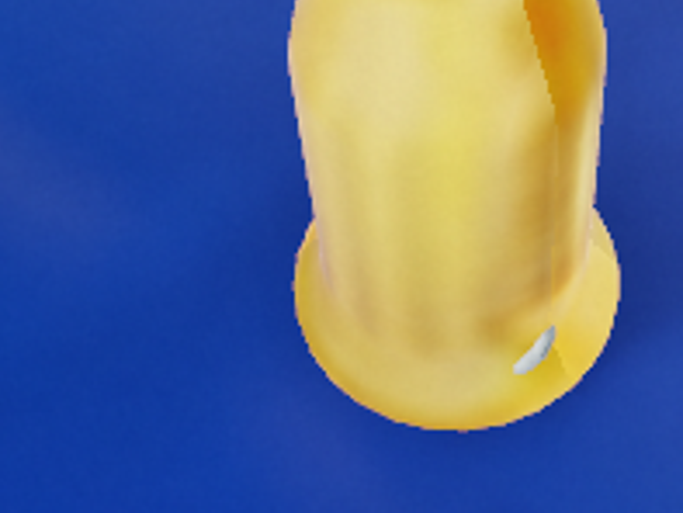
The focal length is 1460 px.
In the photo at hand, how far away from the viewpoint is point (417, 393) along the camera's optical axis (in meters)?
0.143

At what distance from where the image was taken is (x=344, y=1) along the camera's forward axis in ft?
0.358

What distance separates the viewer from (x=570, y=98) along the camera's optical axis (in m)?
0.114

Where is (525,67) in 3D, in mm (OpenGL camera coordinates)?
(14, 14, -109)

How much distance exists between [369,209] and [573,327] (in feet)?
0.104

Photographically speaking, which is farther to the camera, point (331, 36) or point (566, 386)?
point (566, 386)

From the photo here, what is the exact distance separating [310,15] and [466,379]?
0.142ft

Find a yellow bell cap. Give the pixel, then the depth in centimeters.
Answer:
(466, 150), 11.2 centimeters

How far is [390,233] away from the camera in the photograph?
0.123 meters

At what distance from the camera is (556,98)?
11.2cm

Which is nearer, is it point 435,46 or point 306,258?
point 435,46

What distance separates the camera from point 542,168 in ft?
0.384

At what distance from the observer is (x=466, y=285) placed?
12.8cm

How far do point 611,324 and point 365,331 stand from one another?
26 millimetres

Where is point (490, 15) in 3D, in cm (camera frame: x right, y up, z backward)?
(1.1, 1.8, -10.6)

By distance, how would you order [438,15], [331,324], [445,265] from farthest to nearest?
[331,324], [445,265], [438,15]

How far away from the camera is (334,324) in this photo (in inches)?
5.75
